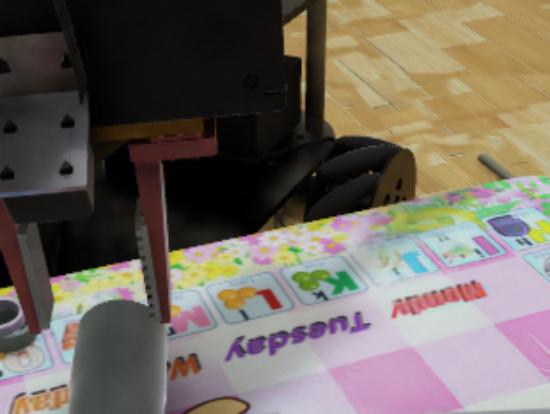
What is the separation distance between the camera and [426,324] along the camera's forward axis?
440 millimetres

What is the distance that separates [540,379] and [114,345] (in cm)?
17.7

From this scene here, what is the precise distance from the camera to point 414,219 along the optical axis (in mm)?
518

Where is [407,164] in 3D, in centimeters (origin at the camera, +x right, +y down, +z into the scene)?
(13.1, -4.1, 98.8)

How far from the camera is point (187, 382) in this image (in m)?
0.406

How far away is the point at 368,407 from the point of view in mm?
393

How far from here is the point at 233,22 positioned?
0.904 ft

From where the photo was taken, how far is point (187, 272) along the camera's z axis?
47.7cm

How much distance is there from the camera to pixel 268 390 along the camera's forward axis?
0.402m

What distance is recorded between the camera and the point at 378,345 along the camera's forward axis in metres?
0.427

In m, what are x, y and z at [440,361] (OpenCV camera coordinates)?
(0.071, 0.066, 0.418)

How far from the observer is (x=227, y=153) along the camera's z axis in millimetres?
988

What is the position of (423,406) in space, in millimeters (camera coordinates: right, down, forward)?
(60, 81, 394)
